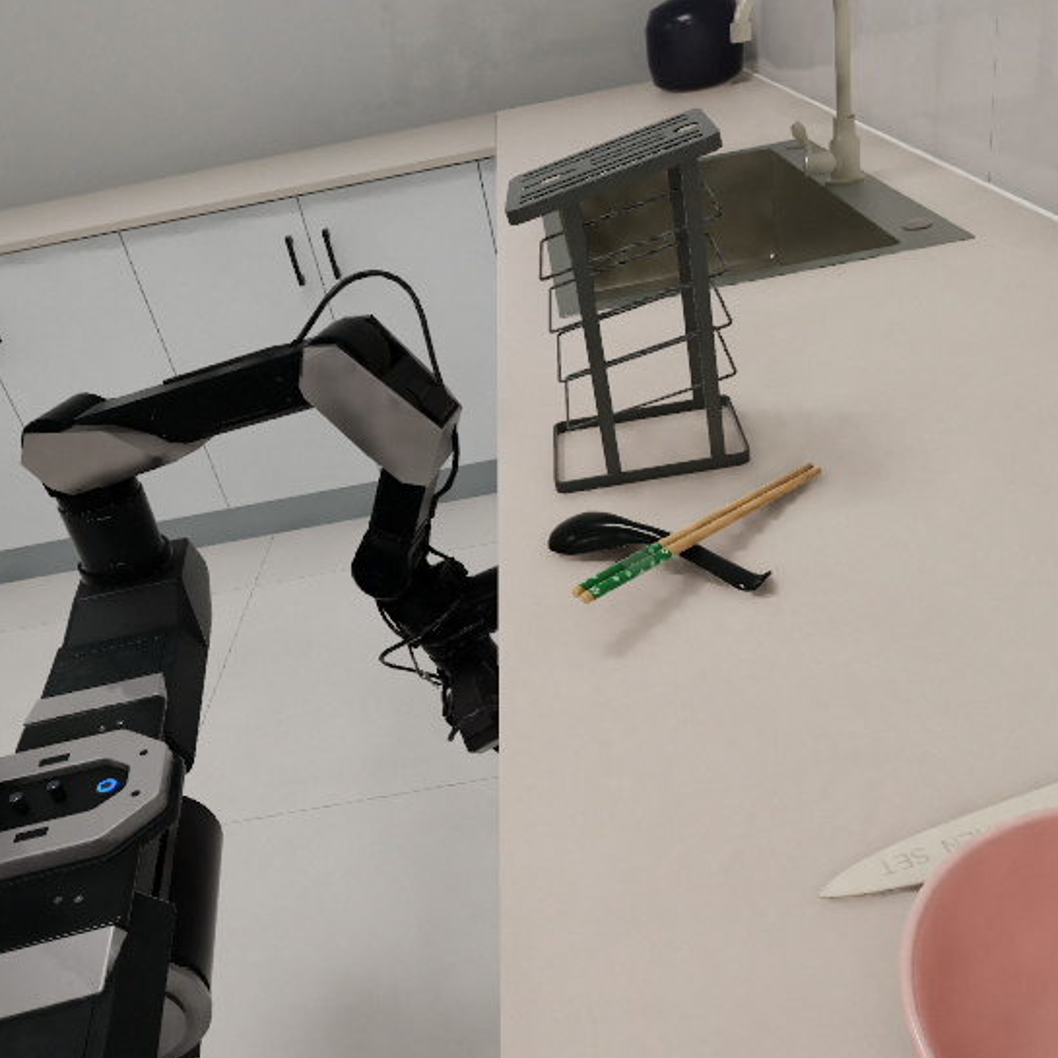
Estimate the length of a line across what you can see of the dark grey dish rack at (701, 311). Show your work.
True size ≈ 22.6 cm
Edge pixels: (607, 140), (663, 477)
Size in the image = sqrt((663 - 607)^2 + (477 - 140)^2) = 342 px
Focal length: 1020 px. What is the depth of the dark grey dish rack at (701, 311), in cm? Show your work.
Depth = focal length * true size / size in the image = 1020 * 22.6 / 342 = 67.4 cm
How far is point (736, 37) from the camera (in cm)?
120.6
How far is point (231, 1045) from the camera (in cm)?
134.3
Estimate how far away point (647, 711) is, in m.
0.514
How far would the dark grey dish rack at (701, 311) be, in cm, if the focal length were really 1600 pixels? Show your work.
Depth = focal length * true size / size in the image = 1600 * 22.6 / 342 = 105.7 cm
